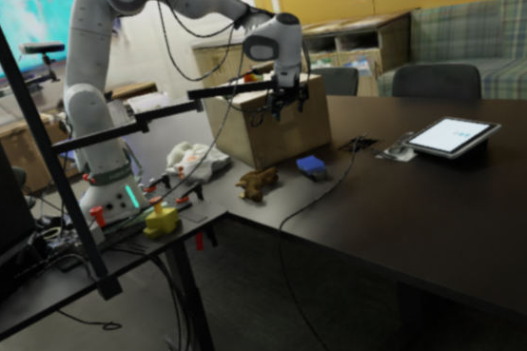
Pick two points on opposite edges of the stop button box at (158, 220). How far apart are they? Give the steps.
Physical size ~ 11.8 cm
Edge pixels: (143, 231), (176, 208)
Size in pixels = sqrt((176 - 143)**2 + (231 - 208)**2) = 40 px
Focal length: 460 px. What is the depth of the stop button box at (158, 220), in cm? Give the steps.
Distance = focal length * physical size / size in pixels = 460 * 11.8 / 40 = 135.7 cm
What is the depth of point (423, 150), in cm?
149.7
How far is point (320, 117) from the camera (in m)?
1.82
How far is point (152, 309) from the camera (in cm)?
241.8
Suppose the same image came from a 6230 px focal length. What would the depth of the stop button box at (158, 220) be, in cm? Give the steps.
Distance = focal length * physical size / size in pixels = 6230 * 11.8 / 40 = 1837.8 cm
